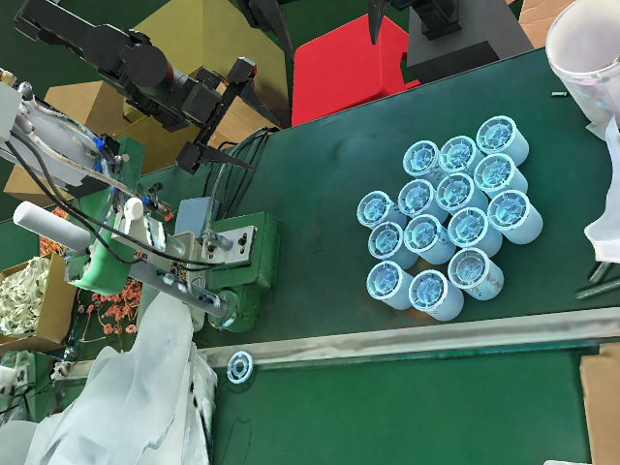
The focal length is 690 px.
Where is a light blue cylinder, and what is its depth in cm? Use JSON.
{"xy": [511, 203], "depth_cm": 87.1}
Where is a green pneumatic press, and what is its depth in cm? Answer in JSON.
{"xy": [244, 284], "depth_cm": 109.9}
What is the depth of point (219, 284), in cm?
113.4
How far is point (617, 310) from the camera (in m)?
0.779
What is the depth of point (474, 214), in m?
0.896
